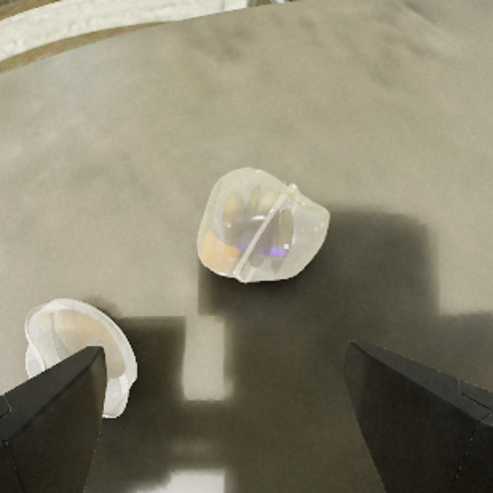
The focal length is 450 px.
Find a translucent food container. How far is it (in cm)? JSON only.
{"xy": [236, 232], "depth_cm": 14.7}
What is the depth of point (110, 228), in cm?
19.0
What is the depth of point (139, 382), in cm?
16.5
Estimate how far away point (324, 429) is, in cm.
15.5
